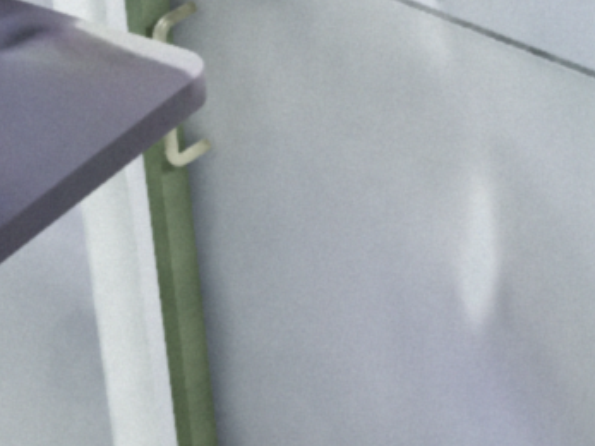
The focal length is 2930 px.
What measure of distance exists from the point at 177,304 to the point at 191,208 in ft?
0.222

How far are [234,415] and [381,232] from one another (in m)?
0.258

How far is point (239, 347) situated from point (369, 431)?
0.115m

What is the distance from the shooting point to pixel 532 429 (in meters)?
1.750

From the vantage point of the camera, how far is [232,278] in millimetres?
1898

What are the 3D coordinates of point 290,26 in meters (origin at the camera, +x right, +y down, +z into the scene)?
(-0.004, -0.116, 1.735)

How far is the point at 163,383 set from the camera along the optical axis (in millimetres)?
1961

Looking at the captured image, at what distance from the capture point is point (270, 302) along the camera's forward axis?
1881 mm

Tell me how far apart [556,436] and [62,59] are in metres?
0.398

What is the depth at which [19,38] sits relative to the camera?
1569 mm

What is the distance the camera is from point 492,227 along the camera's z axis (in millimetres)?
1689

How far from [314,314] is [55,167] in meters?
0.424

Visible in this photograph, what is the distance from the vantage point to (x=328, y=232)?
180.2 cm

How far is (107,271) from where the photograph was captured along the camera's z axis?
188.0 cm

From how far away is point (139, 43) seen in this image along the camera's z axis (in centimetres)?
155.7

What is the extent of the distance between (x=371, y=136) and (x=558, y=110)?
160 millimetres

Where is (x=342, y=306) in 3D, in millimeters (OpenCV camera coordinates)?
(28, 52, 1828)

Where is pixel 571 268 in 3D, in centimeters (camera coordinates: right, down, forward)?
(15.5, 2.6, 165.7)
